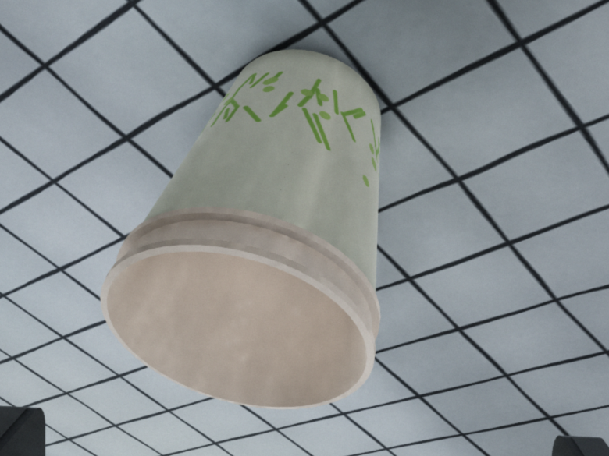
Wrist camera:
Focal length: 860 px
Taking depth into account, the paper cup at (244, 202) and the spot at pixel (154, 82) are 10 centimetres apart.
Comparing the paper cup at (244, 202) and the spot at pixel (154, 82), the more distant object is the spot at pixel (154, 82).
As far as I can tell, the spot at pixel (208, 166) is 23 centimetres from the camera.
In this image, the depth of the spot at pixel (494, 262) is roughly 32 centimetres.
Between the spot at pixel (290, 319) and the spot at pixel (7, 249), the lens is nearest to the spot at pixel (290, 319).
As for the spot at pixel (456, 5) and the spot at pixel (169, 433), the farther away is the spot at pixel (169, 433).
